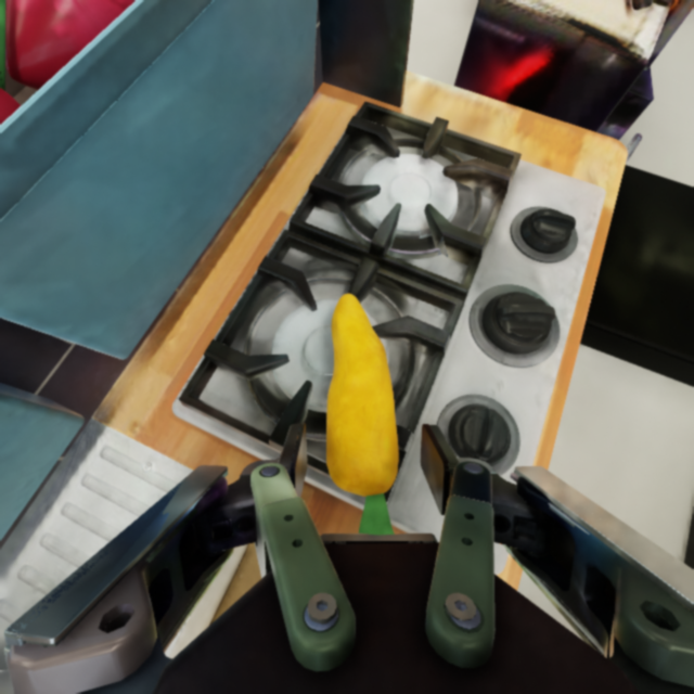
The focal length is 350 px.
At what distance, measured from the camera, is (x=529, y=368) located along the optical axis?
22.6cm

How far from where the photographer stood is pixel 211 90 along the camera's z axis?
0.161 m

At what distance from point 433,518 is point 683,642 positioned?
142 mm

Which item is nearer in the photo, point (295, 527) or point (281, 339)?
point (295, 527)

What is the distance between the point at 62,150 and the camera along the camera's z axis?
0.111 metres

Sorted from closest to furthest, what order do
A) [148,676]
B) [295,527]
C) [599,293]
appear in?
[148,676] → [295,527] → [599,293]

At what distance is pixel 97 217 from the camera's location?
0.134 m

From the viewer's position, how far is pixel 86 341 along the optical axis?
158 millimetres

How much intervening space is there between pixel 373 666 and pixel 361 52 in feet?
1.259

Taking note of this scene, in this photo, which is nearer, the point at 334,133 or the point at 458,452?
the point at 458,452

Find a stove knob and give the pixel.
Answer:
(528, 326)

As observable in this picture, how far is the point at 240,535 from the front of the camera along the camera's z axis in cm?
11.0

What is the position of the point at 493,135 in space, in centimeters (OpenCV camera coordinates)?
(13.2, -19.0, 31.2)

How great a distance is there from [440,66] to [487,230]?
1295 millimetres

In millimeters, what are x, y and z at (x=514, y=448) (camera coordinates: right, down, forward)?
(100, 60, 207)

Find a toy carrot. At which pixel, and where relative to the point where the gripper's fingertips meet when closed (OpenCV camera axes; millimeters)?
(359, 446), offset (-2, -1, -10)

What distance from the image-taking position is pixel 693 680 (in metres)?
0.062

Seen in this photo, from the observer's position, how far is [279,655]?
0.061 metres

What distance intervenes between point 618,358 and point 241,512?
3.284ft
